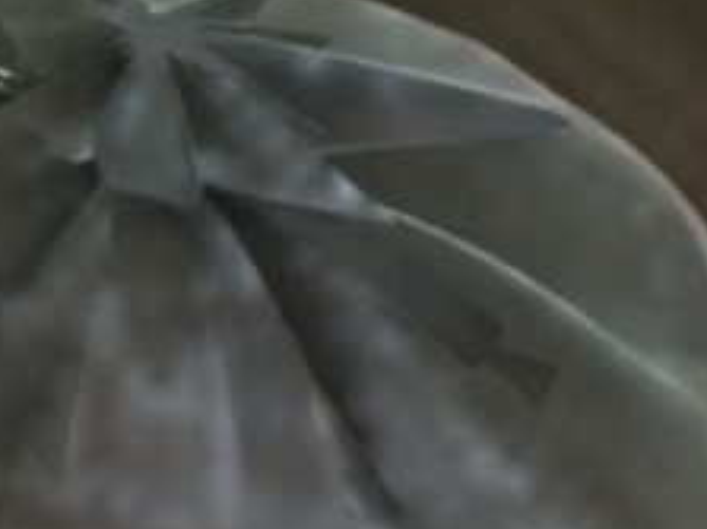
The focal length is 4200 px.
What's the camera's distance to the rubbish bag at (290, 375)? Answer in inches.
23.4
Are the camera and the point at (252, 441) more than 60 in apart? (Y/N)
N
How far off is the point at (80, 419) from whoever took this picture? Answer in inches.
23.4
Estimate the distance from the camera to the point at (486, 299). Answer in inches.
23.9
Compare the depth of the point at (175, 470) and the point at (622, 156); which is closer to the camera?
point at (175, 470)
